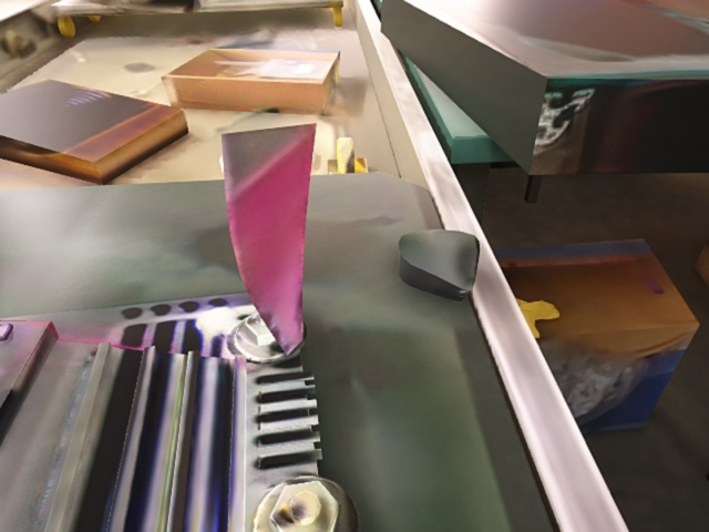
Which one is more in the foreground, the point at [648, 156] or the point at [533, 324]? point at [648, 156]
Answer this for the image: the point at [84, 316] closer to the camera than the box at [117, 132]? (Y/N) Y
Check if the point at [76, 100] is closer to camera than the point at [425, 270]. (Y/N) N
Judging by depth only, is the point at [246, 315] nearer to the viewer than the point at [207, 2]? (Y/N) Y
